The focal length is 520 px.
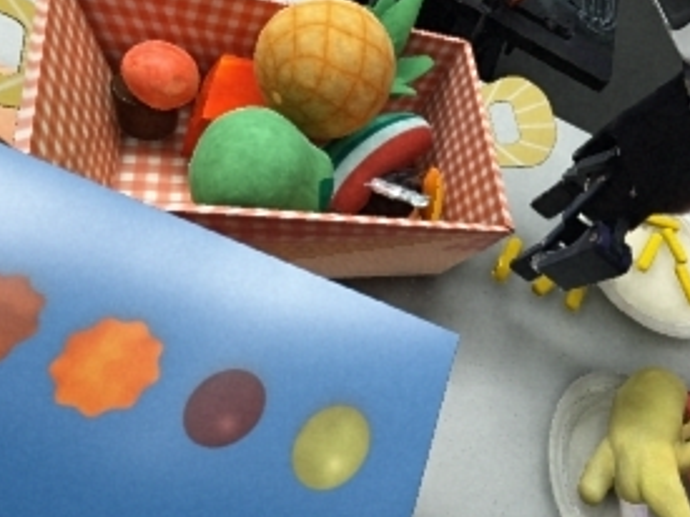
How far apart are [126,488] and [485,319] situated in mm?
287

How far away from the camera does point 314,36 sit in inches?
11.78

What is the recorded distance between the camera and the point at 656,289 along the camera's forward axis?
0.43 metres

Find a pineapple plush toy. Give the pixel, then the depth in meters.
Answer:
(327, 56), 0.299 meters

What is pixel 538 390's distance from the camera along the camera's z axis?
37.1cm

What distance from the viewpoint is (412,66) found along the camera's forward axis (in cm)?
37.4

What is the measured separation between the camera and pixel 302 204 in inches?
12.62

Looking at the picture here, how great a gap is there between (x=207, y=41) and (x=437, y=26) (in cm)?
85.6

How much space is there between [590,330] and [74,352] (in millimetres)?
366

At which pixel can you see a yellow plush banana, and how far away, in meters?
(653, 420), 0.320 meters

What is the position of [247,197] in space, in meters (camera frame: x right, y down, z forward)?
(-0.043, -0.034, 0.294)

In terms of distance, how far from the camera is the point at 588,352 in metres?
0.39

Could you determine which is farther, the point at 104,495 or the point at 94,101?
the point at 94,101

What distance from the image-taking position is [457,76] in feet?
1.28

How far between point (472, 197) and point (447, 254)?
0.04 metres

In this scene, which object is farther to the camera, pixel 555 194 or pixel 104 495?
pixel 555 194

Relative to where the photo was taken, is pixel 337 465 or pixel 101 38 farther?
pixel 101 38

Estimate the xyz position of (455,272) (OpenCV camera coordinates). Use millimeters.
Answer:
(94, 10, 404)

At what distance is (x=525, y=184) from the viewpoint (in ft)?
1.52
